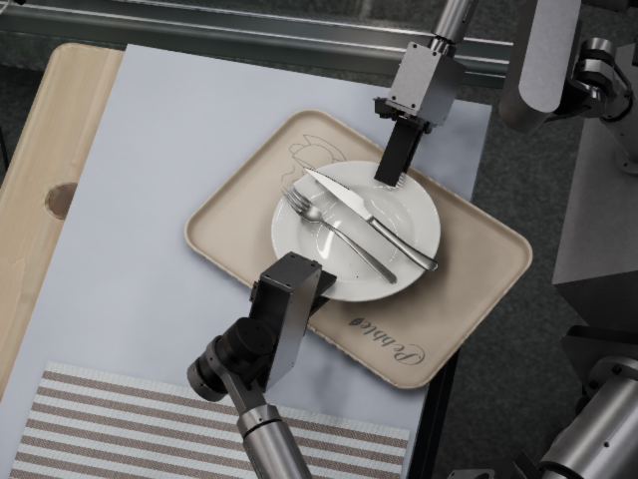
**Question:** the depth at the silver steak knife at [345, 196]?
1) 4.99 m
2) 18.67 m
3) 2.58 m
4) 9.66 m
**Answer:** 3) 2.58 m

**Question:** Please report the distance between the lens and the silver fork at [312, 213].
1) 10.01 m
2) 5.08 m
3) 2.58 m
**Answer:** 3) 2.58 m

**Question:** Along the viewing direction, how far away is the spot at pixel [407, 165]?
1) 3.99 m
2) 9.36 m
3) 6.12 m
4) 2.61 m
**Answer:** 4) 2.61 m

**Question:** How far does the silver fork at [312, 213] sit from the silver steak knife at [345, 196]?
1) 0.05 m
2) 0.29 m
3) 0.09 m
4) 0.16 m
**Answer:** 1) 0.05 m

